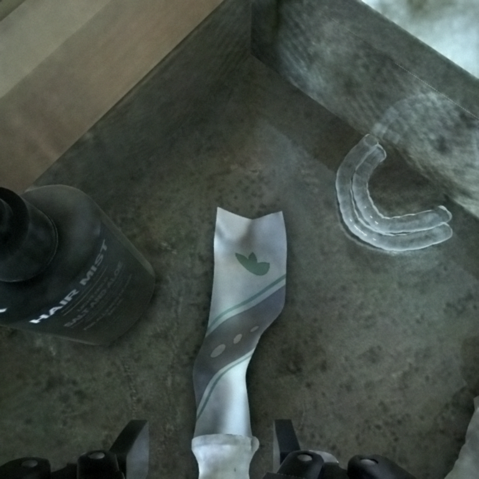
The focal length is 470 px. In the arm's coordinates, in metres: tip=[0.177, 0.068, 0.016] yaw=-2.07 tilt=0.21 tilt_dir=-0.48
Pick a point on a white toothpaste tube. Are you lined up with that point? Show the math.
White toothpaste tube: pixel (241, 314)
Spot straight below the gripper: (215, 427)
Error right in the image ≈ 0.013 m
Error up in the image ≈ 0.060 m
Image right, in the arm's axes = (cos(yaw), sin(yaw)) = (cos(-2.07), sin(-2.07)) = (-0.479, -0.878)
Image up, in the arm's axes = (-sin(yaw), cos(yaw)) = (0.878, -0.479)
Move = error right × image right + error up × image up = 0.013 × (-0.479, -0.878) + 0.060 × (0.878, -0.479) = (0.046, -0.040) m
Goal = tip + move = (0.177, 0.068) + (0.046, -0.040) = (0.223, 0.028) m
Length of the move = √(0.046² + (-0.040)²) = 0.061 m
Lined up (within 0.02 m)? 0.061 ≥ 0.02, so no
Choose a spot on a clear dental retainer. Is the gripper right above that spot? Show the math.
Clear dental retainer: pixel (345, 192)
Spot straight below the gripper: (215, 427)
Error right in the image ≈ 0.078 m
Error up in the image ≈ 0.136 m
Image right, in the arm's axes = (cos(yaw), sin(yaw)) = (cos(-2.07), sin(-2.07)) = (-0.479, -0.878)
Image up, in the arm's axes = (-sin(yaw), cos(yaw)) = (0.878, -0.479)
Move = error right × image right + error up × image up = 0.078 × (-0.479, -0.878) + 0.136 × (0.878, -0.479) = (0.082, -0.134) m
Goal = tip + move = (0.177, 0.068) + (0.082, -0.134) = (0.259, -0.066) m
Length of the move = √(0.082² + (-0.134)²) = 0.157 m
Lined up (within 0.02 m)? 0.157 ≥ 0.02, so no
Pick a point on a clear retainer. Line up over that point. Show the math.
Clear retainer: pixel (425, 218)
Spot straight below the gripper: (215, 427)
Error right in the image ≈ 0.125 m
Error up in the image ≈ 0.117 m
Image right, in the arm's axes = (cos(yaw), sin(yaw)) = (cos(-2.07), sin(-2.07)) = (-0.479, -0.878)
Image up, in the arm's axes = (-sin(yaw), cos(yaw)) = (0.878, -0.479)
Move = error right × image right + error up × image up = 0.125 × (-0.479, -0.878) + 0.117 × (0.878, -0.479) = (0.043, -0.166) m
Goal = tip + move = (0.177, 0.068) + (0.043, -0.166) = (0.220, -0.098) m
Length of the move = √(0.043² + (-0.166)²) = 0.171 m
Already lined up (within 0.02 m)? 0.171 ≥ 0.02, so no
